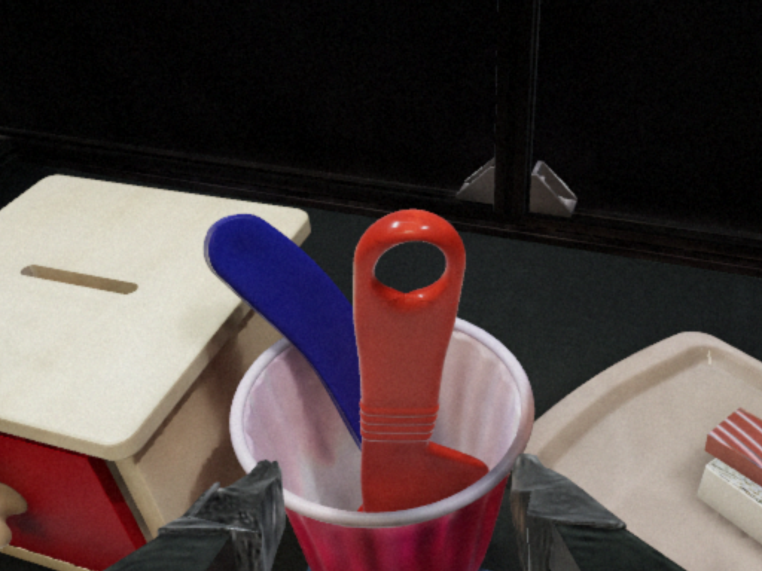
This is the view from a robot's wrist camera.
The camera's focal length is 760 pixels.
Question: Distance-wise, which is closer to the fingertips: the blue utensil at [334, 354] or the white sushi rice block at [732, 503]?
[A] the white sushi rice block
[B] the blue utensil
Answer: B

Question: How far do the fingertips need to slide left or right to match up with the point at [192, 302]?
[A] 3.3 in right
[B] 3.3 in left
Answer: B

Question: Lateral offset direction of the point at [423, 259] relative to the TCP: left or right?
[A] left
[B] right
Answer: B

